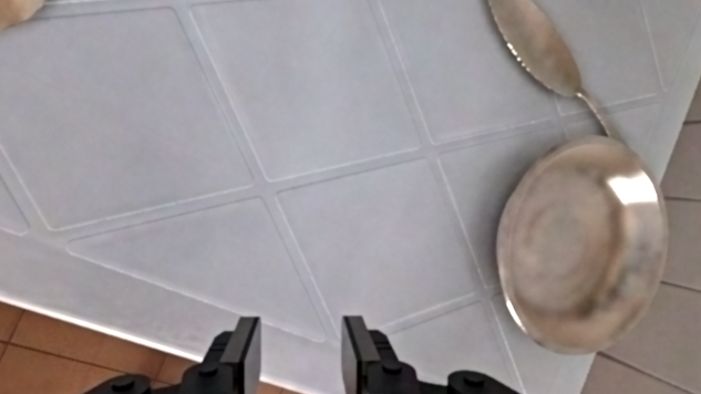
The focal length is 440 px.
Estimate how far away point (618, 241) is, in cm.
34.1
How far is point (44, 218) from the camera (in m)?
0.22
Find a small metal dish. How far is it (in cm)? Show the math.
Location: (565, 232)
Edge pixels: (581, 136), (581, 354)
Span in the image = 354 - 136 = 218 px
Actual span ≈ 15.1 cm
Distance from the camera = focal length * actual span / span in the image = 440 * 15.1 / 218 = 30.5 cm
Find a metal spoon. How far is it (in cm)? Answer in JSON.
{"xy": [515, 14], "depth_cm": 30.0}
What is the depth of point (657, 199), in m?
0.32
